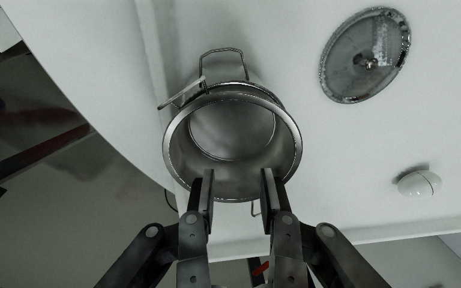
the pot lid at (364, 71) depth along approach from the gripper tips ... 0.117m.
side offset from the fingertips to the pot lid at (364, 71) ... 0.138m to the right.
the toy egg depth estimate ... 0.313m.
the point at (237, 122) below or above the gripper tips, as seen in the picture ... Above.
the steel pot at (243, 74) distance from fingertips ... 0.084m.
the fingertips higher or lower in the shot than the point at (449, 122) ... Lower.
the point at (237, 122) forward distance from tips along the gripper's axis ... 0.053m.
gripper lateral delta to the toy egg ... 0.270m to the right.
